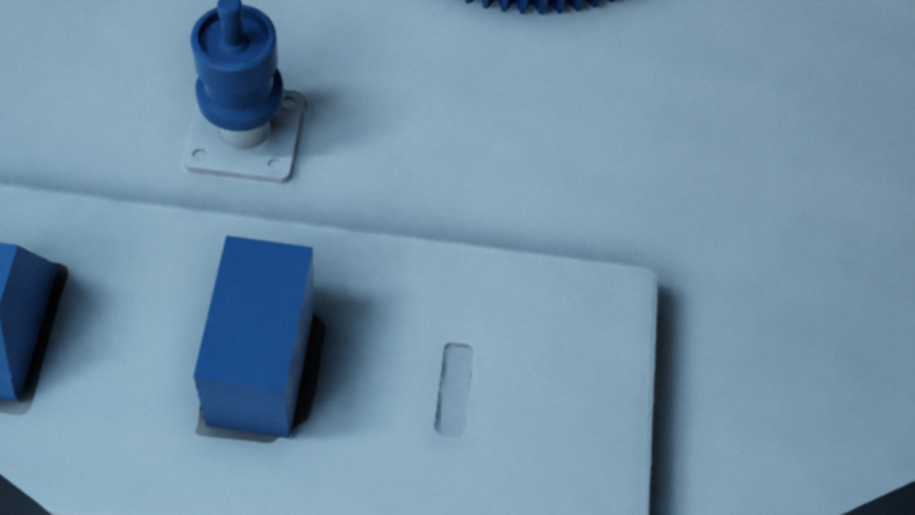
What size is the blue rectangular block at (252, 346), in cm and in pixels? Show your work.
Actual size ~ 2.6 cm
Edges: (237, 430), (272, 241)
Size in the image = sqrt((272 - 237)**2 + (430 - 241)**2) = 192 px
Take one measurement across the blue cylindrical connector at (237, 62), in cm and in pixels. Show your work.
Actual size ~ 1.2 cm
Edges: (194, 67), (278, 58)
Size in the image = sqrt((278 - 194)**2 + (67 - 58)**2) = 84 px
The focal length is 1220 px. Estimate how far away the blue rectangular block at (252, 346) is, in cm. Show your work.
Depth = focal length * actual size / size in the image = 1220 * 2.6 / 192 = 16.5 cm
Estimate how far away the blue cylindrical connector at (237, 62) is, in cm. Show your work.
Depth = focal length * actual size / size in the image = 1220 * 1.2 / 84 = 17.4 cm
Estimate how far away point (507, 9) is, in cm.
21.2
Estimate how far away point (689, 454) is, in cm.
17.5
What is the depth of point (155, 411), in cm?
16.9
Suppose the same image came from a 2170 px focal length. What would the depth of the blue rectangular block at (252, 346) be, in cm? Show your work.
Depth = focal length * actual size / size in the image = 2170 * 2.6 / 192 = 29.4 cm
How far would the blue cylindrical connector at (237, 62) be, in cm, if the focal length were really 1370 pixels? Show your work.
Depth = focal length * actual size / size in the image = 1370 * 1.2 / 84 = 19.6 cm
